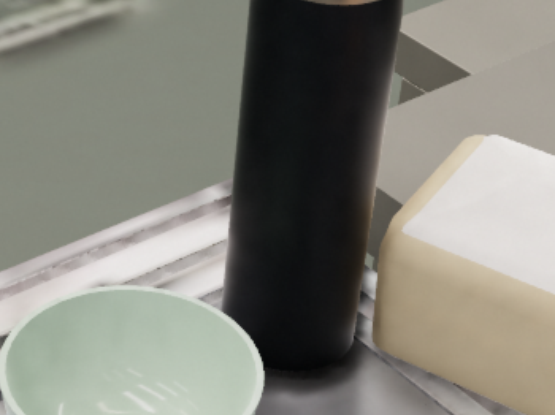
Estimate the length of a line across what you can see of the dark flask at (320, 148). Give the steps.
True size ≈ 6.3 cm
Edges: (236, 136), (380, 157)
Size in the image = √((380 - 236)² + (157 - 136)²) = 146 px
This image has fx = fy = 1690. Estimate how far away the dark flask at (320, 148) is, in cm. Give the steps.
Distance = focal length × true size / size in the image = 1690 × 6.3 / 146 = 72.9 cm
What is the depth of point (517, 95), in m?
0.98
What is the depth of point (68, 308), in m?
0.74
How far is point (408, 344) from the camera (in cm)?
78.1
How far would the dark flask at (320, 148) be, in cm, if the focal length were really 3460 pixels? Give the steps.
Distance = focal length × true size / size in the image = 3460 × 6.3 / 146 = 149.3 cm
